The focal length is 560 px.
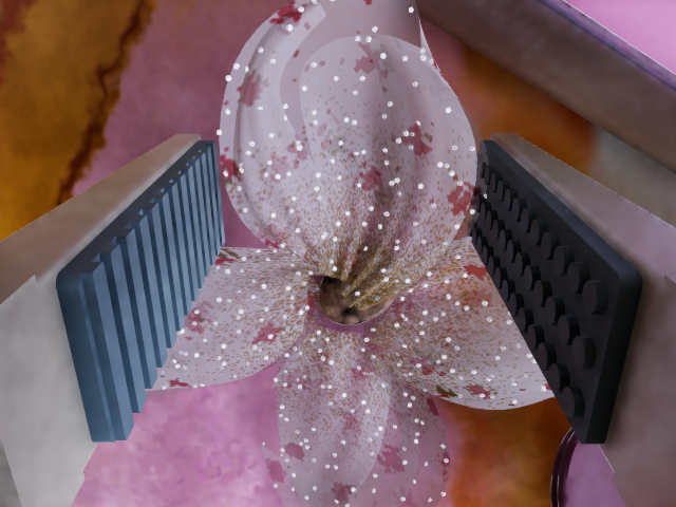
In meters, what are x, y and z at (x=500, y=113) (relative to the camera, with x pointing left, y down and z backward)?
(-0.034, -0.029, -0.117)

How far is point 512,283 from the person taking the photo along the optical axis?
7.8cm

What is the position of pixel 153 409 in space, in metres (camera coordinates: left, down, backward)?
(0.043, 0.037, -0.132)

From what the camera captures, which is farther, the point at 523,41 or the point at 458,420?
the point at 458,420

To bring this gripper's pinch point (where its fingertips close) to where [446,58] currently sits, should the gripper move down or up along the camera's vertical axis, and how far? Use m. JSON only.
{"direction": "up", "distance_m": 0.028}

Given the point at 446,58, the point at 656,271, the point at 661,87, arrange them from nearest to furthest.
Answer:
the point at 656,271, the point at 661,87, the point at 446,58

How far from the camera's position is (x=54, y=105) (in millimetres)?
124

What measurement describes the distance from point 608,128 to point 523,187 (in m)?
0.05

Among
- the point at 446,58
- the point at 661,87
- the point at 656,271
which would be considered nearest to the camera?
the point at 656,271

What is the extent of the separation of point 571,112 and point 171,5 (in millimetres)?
86

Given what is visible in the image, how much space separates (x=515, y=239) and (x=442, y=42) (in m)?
0.06

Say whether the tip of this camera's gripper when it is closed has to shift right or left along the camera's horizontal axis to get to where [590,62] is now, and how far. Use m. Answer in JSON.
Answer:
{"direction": "right", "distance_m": 0.036}

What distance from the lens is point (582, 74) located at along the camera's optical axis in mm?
90

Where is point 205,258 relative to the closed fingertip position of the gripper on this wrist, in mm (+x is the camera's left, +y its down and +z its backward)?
(22, 13, 13)

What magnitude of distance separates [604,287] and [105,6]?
0.12 metres

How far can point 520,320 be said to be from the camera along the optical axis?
72 millimetres

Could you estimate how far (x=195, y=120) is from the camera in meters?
0.12

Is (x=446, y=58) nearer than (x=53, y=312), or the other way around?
(x=53, y=312)

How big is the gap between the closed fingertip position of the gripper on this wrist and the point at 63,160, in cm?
6.7

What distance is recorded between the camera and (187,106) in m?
0.12

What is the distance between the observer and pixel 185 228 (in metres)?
0.08

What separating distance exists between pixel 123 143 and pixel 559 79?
90 mm

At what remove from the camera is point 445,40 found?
0.12 metres

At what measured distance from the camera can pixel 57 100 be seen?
0.12 meters

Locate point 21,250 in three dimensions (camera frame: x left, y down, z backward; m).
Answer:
(0.029, 0.000, -0.052)

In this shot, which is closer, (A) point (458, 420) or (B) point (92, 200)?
(B) point (92, 200)
